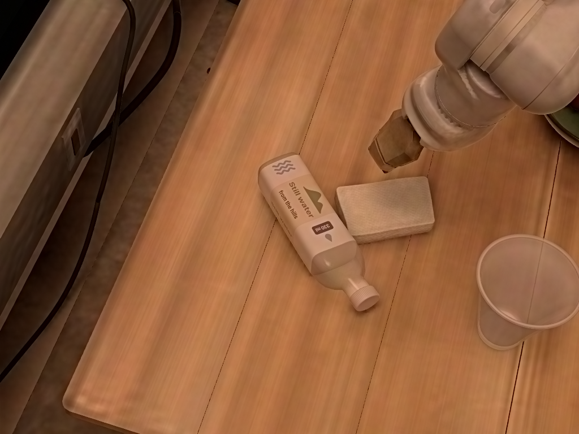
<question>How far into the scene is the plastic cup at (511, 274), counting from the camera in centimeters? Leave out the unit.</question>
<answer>105.6</answer>
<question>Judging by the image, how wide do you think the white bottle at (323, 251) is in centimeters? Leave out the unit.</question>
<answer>6.2</answer>
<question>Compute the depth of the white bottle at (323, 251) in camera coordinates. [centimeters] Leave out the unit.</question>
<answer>106.9</answer>
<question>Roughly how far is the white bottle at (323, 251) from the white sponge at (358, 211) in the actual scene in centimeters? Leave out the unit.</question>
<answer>9.7</answer>
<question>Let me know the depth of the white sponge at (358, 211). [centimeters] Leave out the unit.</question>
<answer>114.1</answer>
